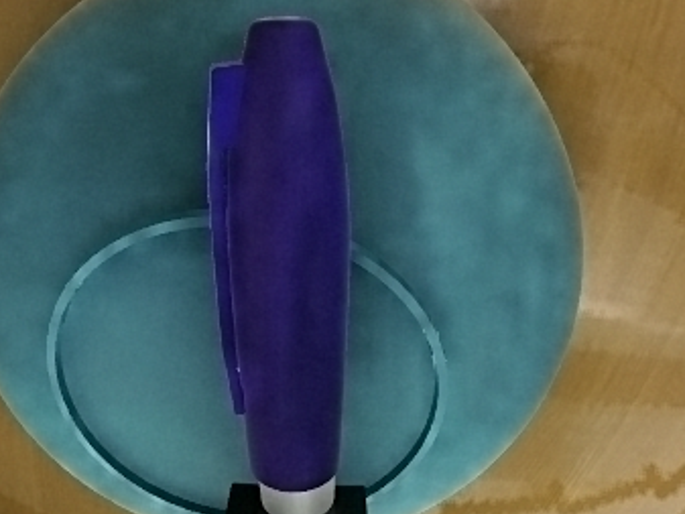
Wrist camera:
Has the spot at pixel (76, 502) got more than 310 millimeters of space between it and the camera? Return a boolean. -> False
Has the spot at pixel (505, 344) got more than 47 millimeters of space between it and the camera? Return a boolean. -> True
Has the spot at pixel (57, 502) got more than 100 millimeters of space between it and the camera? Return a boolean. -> True
